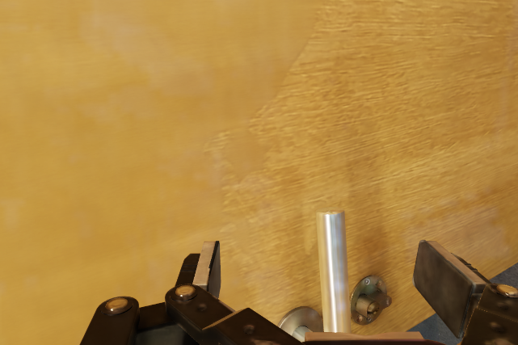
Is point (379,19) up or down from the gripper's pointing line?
up
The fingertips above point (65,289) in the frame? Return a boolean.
true
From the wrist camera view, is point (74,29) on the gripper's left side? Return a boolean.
true
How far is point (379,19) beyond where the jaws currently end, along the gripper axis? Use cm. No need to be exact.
17 cm
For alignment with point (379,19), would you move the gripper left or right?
right
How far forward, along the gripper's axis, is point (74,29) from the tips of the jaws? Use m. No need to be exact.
0.06 m
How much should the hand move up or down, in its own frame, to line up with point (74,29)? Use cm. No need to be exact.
10 cm up
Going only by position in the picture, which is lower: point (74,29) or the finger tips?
the finger tips
